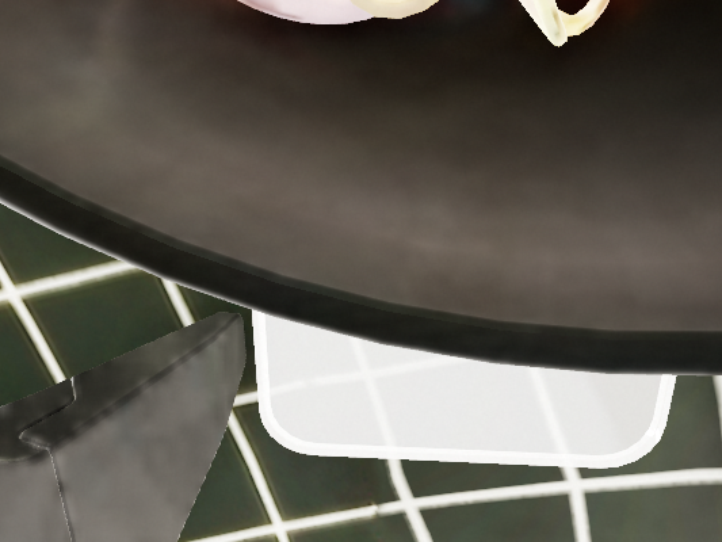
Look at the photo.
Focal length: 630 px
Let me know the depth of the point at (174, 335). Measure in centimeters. Approx. 10.0 cm
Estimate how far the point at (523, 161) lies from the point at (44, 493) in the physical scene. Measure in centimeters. Approx. 5.9 cm
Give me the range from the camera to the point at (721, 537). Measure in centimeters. Approx. 13.1 cm
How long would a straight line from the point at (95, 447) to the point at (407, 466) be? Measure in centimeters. Approx. 8.2 cm
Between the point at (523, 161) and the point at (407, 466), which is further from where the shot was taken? The point at (407, 466)
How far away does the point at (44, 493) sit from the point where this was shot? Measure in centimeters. Approx. 6.4 cm
